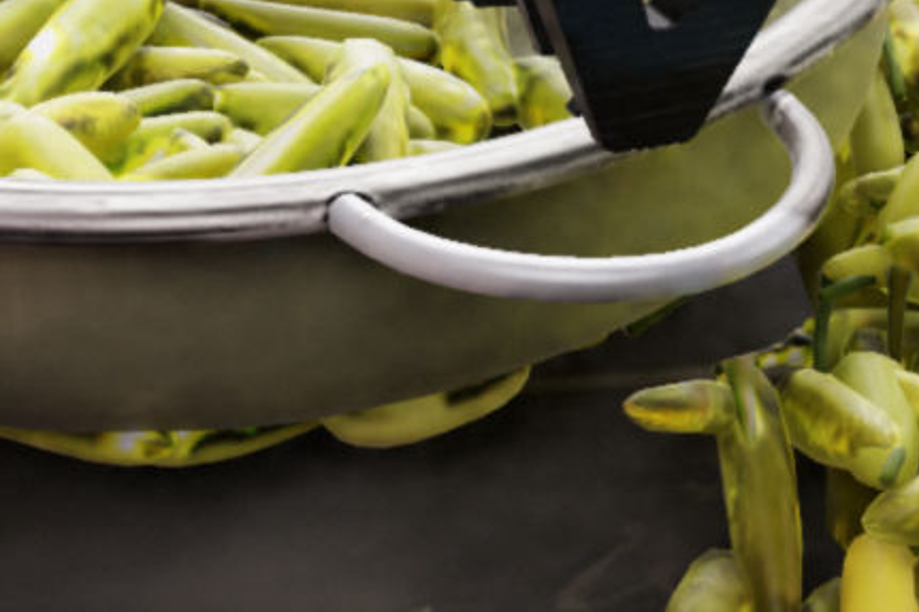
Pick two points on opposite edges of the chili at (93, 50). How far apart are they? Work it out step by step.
Real size: about 1.4 cm
Edge pixels: (55, 12), (114, 72)
Apparent size = sqrt((114 - 55)^2 + (72 - 12)^2) = 84 px
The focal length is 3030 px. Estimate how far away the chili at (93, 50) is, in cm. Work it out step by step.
Distance = focal length * real size / apparent size = 3030 * 1.4 / 84 = 50.5 cm
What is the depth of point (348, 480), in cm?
46.6
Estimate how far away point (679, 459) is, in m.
0.478
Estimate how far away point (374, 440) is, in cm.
43.3
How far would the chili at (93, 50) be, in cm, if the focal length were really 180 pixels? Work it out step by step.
Distance = focal length * real size / apparent size = 180 * 1.4 / 84 = 3.0 cm
